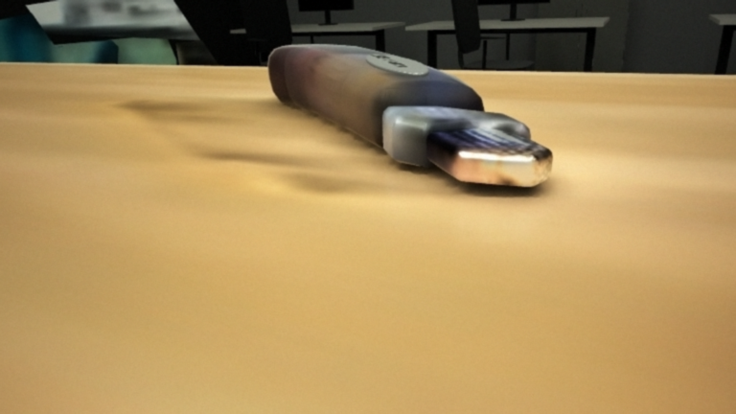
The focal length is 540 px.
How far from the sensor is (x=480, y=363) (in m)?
0.074

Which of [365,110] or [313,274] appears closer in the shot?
[313,274]

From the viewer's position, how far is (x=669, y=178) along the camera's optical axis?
0.462ft

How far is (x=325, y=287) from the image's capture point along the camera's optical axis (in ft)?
0.314

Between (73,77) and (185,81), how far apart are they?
11.6cm

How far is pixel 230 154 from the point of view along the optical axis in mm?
182

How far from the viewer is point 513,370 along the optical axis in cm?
7.3

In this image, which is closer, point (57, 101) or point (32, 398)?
point (32, 398)

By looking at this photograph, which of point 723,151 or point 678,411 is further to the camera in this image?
point 723,151

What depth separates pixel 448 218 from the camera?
0.401 ft

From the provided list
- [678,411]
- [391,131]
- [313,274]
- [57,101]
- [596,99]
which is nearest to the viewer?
[678,411]

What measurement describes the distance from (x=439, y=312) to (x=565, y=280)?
0.025 metres

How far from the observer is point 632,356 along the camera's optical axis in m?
0.075

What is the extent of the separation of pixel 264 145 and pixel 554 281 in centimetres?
12.4

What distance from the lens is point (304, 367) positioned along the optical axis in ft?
0.247

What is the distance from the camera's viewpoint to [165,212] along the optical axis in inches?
5.28

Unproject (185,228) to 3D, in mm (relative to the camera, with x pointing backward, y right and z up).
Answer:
(-124, -42, -5)

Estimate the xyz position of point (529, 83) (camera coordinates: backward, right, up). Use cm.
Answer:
(-28.9, 8.6, 6.5)

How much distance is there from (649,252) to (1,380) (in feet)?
0.356

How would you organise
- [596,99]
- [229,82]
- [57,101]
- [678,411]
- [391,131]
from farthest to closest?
[229,82] → [57,101] → [596,99] → [391,131] → [678,411]

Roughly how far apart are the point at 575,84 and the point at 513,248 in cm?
20.3

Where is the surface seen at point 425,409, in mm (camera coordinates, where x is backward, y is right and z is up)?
(-67, 7, -25)

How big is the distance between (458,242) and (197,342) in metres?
0.054
